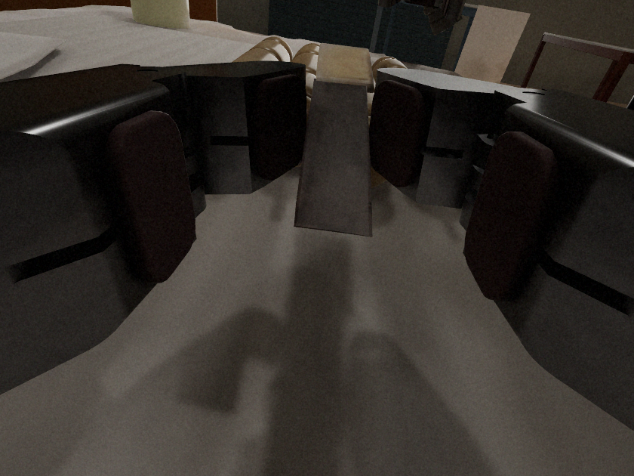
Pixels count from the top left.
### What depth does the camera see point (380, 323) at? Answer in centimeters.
14.4 centimeters

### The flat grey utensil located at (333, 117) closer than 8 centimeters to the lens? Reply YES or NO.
NO

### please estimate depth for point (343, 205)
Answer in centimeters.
9.5 centimeters

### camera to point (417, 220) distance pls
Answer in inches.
8.7 inches

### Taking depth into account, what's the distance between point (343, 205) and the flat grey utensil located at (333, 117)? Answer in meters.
0.052 meters

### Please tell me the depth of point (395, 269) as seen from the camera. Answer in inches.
6.9 inches

